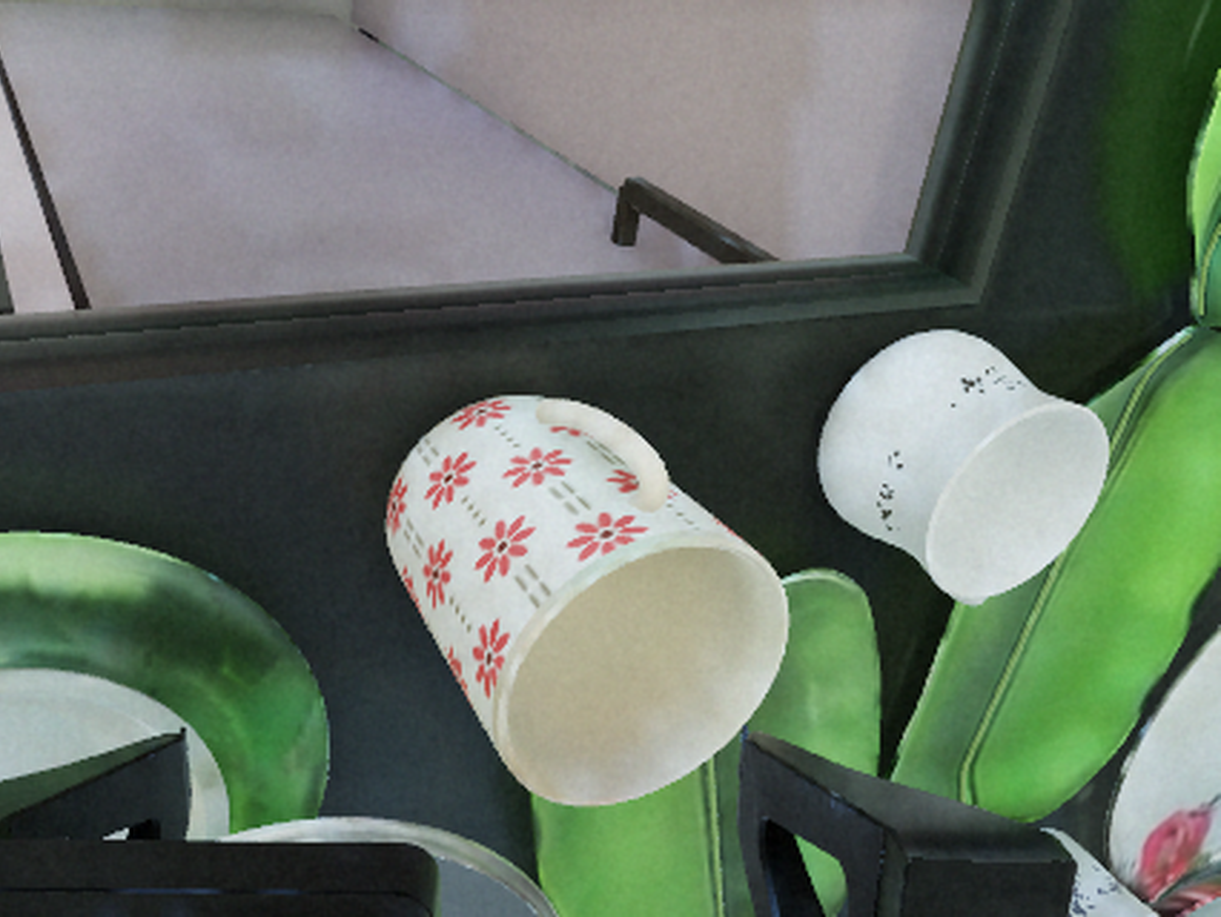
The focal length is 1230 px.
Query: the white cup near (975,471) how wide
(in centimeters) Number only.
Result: 8.9
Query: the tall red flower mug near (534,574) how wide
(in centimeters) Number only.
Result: 7.4
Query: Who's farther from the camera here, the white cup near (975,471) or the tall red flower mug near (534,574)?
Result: white cup
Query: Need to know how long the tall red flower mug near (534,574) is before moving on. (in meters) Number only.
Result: 0.116
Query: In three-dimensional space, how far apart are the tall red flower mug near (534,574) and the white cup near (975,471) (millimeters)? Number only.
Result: 221
